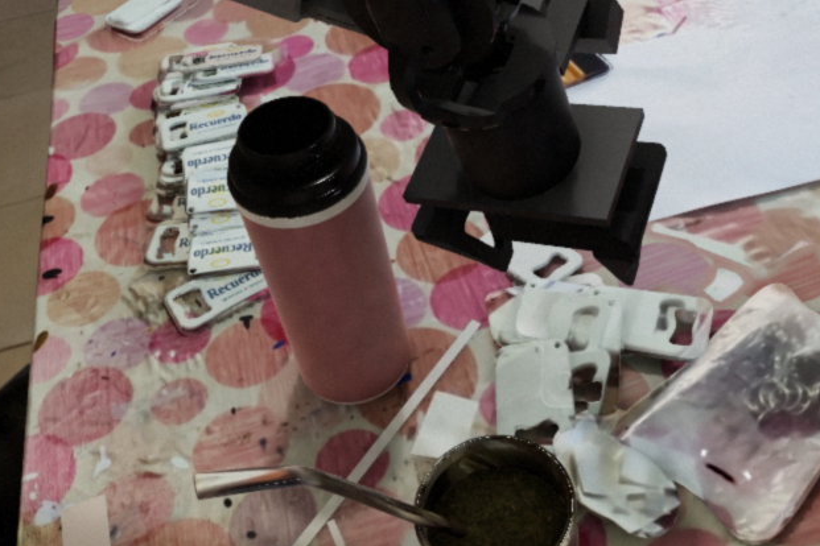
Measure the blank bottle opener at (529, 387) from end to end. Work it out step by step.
Physical size ~ 5.0 cm
Opposite edges: (495, 389), (572, 385)
Size in pixels = sqrt((572 - 495)**2 + (389 - 385)**2) = 77 px
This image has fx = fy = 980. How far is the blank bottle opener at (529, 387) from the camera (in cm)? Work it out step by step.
Depth = focal length * physical size / size in pixels = 980 * 5.0 / 77 = 63.6 cm
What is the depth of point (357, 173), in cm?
52.1
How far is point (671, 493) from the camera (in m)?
0.558
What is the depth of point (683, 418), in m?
0.582
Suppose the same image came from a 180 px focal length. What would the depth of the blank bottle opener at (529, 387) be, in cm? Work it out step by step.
Depth = focal length * physical size / size in pixels = 180 * 5.0 / 77 = 11.7 cm
